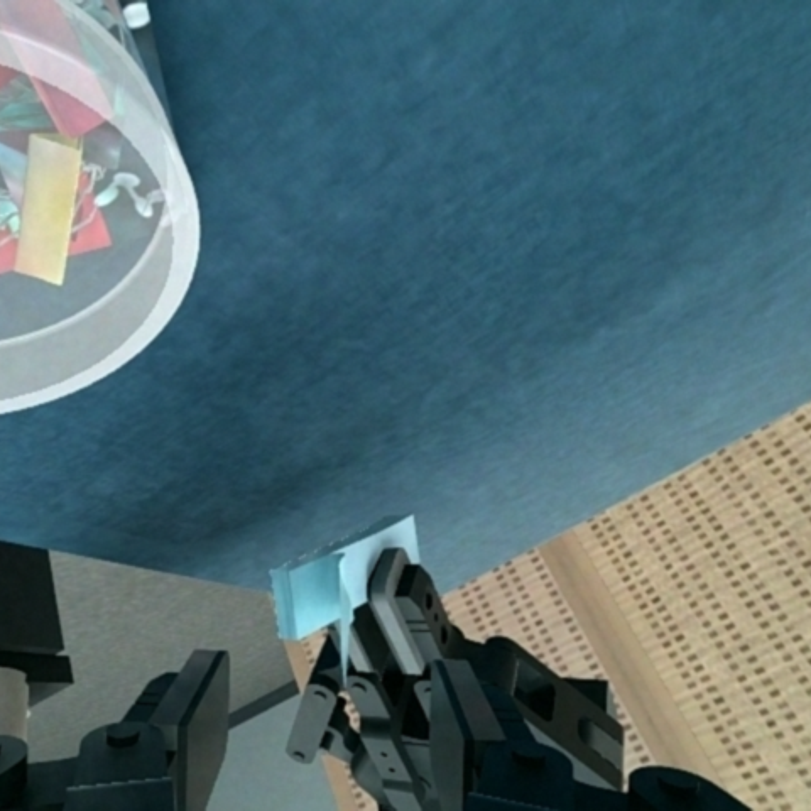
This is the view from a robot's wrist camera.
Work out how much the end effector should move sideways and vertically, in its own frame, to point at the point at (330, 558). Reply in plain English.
It's 0.1 centimetres left and 1.6 centimetres up in the gripper's frame.

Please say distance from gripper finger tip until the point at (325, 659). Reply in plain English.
approx 12.3 centimetres

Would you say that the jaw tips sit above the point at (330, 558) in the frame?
No.

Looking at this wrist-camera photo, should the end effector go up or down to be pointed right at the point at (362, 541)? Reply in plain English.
Go up.

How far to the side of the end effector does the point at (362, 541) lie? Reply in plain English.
Roughly 0.9 centimetres right.

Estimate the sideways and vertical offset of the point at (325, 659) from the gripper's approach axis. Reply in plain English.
Move 0.4 centimetres left and 3.3 centimetres down.

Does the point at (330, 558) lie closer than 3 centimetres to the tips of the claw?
No

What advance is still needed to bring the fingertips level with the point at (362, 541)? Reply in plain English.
Estimated 8.1 centimetres.

